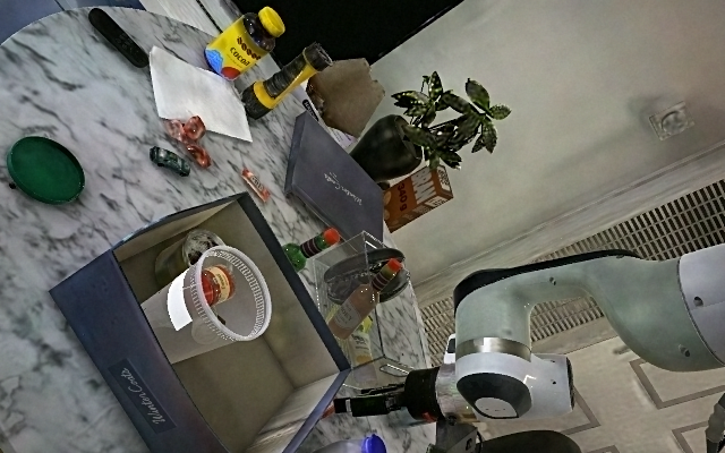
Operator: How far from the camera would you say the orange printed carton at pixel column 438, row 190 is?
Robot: Around 5 feet.
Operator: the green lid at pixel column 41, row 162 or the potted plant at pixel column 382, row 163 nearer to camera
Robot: The green lid.
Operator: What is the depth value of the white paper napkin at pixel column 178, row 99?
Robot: Around 3 feet.
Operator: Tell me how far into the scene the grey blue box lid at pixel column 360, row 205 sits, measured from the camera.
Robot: Around 4 feet.
